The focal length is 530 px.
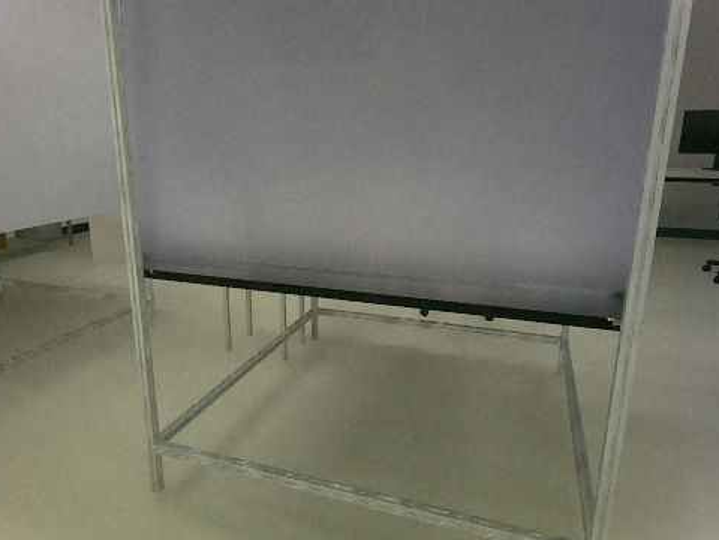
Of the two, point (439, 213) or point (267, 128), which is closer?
point (439, 213)

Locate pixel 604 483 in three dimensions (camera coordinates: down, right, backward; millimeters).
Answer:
(444, 507, -1138)

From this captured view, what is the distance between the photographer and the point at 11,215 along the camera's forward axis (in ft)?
6.418

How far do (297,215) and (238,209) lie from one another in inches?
6.23

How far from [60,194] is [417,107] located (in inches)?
69.36

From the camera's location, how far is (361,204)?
1.187 meters

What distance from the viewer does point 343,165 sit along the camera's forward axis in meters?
1.180

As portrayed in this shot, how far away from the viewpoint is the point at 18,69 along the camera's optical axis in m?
1.935

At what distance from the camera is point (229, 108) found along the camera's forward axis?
4.052ft

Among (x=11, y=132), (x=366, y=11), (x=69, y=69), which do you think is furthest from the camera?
(x=69, y=69)

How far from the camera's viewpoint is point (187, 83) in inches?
49.43

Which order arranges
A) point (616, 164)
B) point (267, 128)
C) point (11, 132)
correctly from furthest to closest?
1. point (11, 132)
2. point (267, 128)
3. point (616, 164)

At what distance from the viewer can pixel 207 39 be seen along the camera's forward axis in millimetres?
1216

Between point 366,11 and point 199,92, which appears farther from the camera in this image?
point 199,92

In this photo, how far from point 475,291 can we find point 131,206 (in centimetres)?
89.0

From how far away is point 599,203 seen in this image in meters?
1.045

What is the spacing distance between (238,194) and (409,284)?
0.470 meters

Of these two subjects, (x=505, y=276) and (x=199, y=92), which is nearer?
(x=505, y=276)

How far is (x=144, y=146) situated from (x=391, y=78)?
26.31 inches

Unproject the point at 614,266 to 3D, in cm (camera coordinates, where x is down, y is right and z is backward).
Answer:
(-0.8, 49.4, -106.4)

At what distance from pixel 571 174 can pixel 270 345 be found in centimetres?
151.3

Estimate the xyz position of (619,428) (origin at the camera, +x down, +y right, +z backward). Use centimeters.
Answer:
(31.7, 52.0, -110.0)

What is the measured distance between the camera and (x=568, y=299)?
1.103 meters
